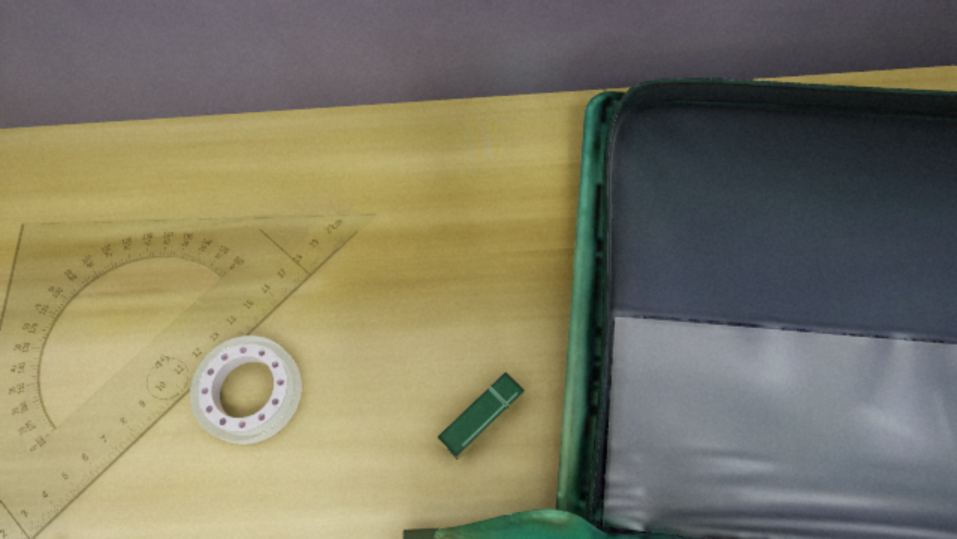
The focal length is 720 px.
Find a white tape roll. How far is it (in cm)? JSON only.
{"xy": [281, 406], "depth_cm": 29.4}
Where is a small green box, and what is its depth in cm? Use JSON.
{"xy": [495, 396], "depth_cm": 29.2}
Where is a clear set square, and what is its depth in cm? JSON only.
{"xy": [254, 255], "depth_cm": 33.1}
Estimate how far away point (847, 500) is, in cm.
26.2
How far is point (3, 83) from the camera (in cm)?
33.2
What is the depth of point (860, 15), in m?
0.31
